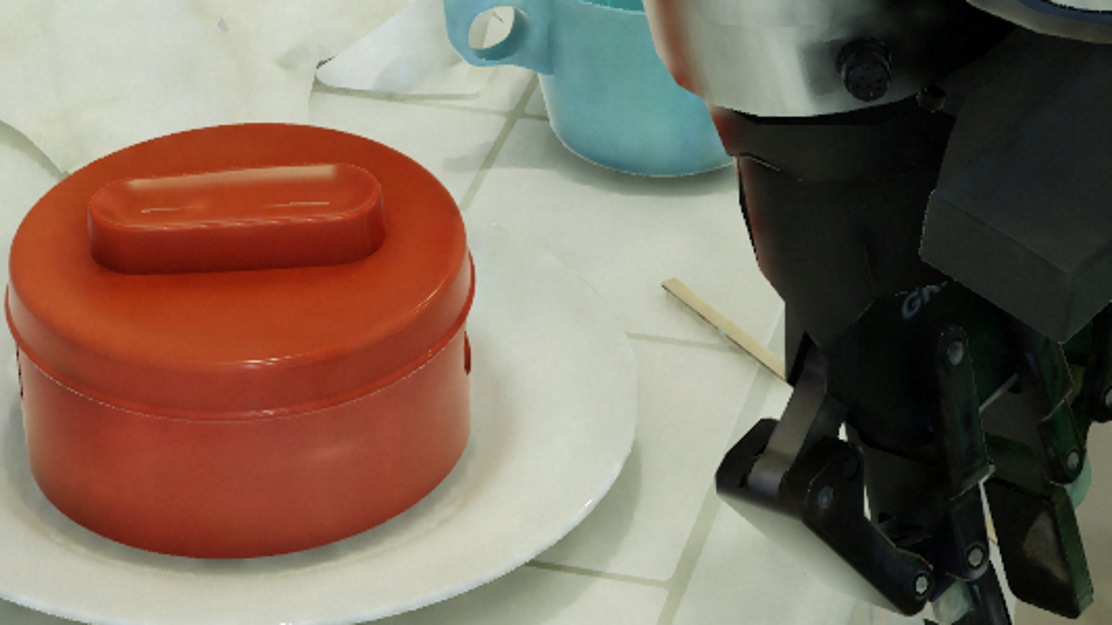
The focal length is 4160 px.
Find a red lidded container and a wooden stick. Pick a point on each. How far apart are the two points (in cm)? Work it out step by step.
Red lidded container: pixel (198, 263), depth: about 106.9 cm
Wooden stick: pixel (727, 326), depth: about 116.7 cm
Difference in the image plane: about 14.3 cm
Depth difference = 116.7 - 106.9 = 9.8 cm
Distance = sqrt(difference in the image plane^2 + depth difference^2) = sqrt(14.3^2 + 9.8^2) = 17.3 cm
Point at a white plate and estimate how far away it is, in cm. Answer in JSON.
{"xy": [1, 540], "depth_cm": 105.9}
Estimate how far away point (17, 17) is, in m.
1.29
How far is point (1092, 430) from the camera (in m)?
2.77
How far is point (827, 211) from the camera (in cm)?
90.5
